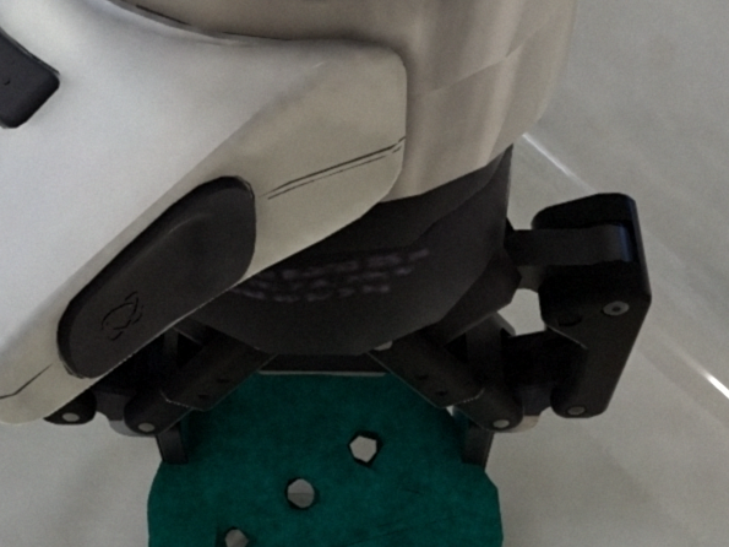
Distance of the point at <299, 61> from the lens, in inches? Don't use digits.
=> Six inches.
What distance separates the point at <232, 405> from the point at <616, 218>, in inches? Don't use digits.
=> Five inches.
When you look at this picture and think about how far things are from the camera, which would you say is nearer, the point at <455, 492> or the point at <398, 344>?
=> The point at <398, 344>.
